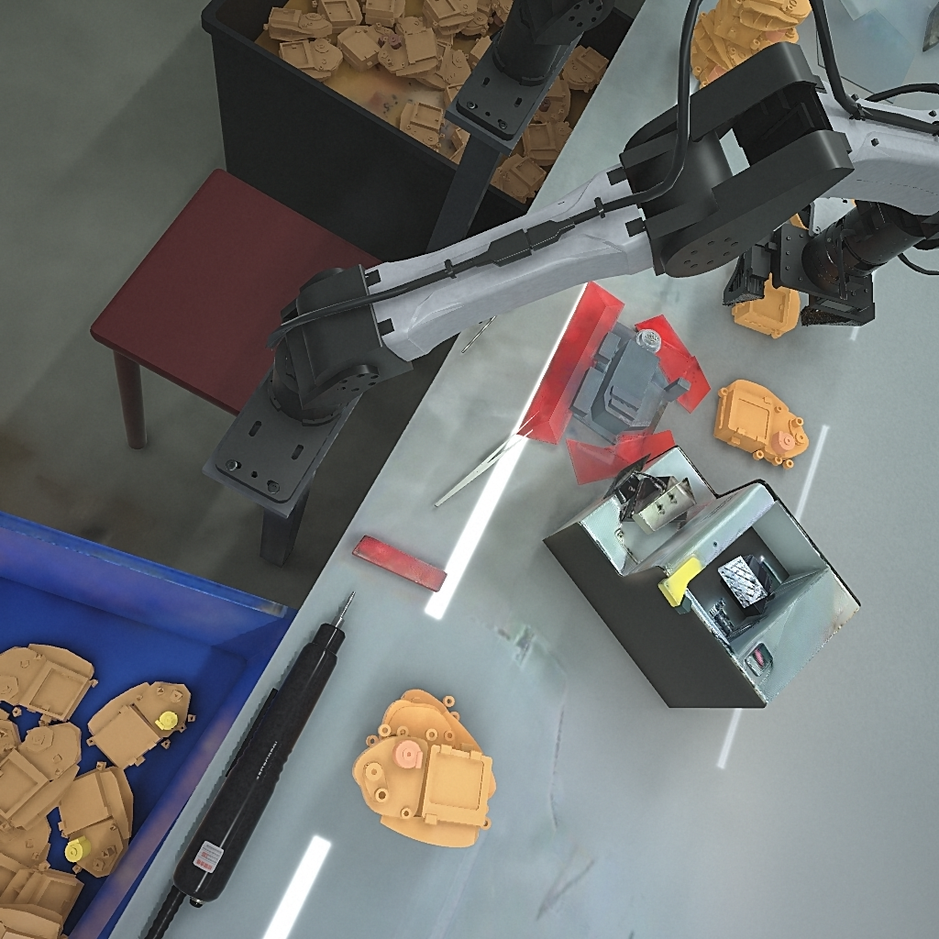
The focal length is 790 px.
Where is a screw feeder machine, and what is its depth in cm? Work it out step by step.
Position in the image: (676, 605)
Edge pixels: (621, 470), (787, 684)
Apparent size = sqrt((787 - 621)**2 + (684 - 470)**2) = 271 px
True size ~ 20.9 cm
Distance from the camera = focal length * true size / apparent size = 790 * 20.9 / 271 = 60.9 cm
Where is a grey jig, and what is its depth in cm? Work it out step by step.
Position in the image: (630, 367)
Edge pixels: (591, 429), (661, 346)
Apparent size = sqrt((661 - 591)**2 + (429 - 346)**2) = 109 px
True size ~ 11.2 cm
Distance from the camera = focal length * true size / apparent size = 790 * 11.2 / 109 = 81.2 cm
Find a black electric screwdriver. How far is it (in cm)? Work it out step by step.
Position in the image: (249, 764)
Edge pixels: (247, 734), (287, 756)
Apparent size = sqrt((287 - 247)**2 + (756 - 734)**2) = 46 px
True size ~ 3.5 cm
Distance from the camera = focal length * true size / apparent size = 790 * 3.5 / 46 = 60.1 cm
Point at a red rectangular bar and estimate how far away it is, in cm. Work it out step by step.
Position in the image: (373, 555)
Edge pixels: (357, 543), (443, 584)
Apparent size = sqrt((443 - 357)**2 + (584 - 543)**2) = 95 px
True size ~ 8.1 cm
Distance from the camera = focal length * true size / apparent size = 790 * 8.1 / 95 = 67.4 cm
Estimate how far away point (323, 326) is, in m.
0.57
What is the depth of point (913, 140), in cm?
52.5
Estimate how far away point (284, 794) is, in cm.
60.4
